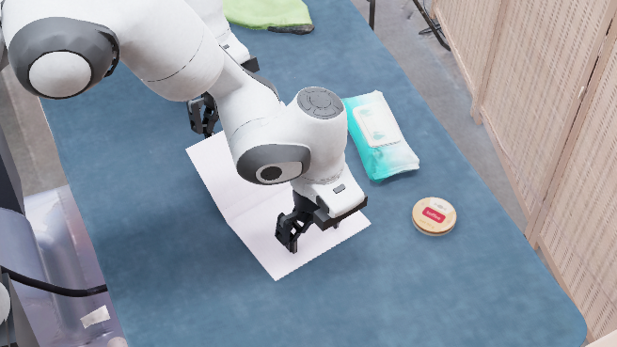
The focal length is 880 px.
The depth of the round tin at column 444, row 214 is 5.2 ft.
